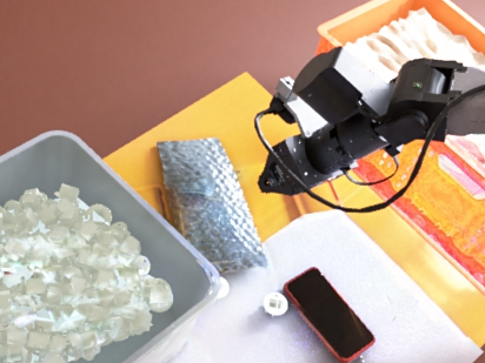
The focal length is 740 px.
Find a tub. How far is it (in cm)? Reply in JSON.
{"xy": [27, 291], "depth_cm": 84.6}
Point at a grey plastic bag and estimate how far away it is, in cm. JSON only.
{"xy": [220, 220], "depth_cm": 102.2}
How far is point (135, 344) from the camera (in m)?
0.928
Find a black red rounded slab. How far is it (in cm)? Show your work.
Position in the image: (317, 298)
Edges: (296, 275), (361, 354)
Size in pixels = √((361 - 296)² + (354 - 275)²) = 102 px
Actual size ≈ 13.9 cm
Distance = focal length × actual size / size in pixels = 740 × 13.9 / 102 = 100.8 cm
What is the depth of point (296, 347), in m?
0.984
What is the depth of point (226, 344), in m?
0.963
